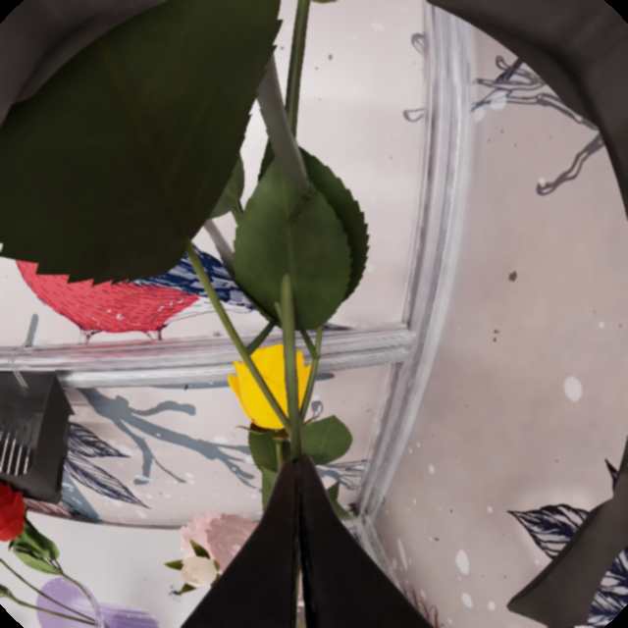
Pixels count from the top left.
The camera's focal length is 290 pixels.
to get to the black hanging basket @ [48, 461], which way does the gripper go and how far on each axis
That's 236 millimetres left, 104 millimetres down and 53 millimetres forward.
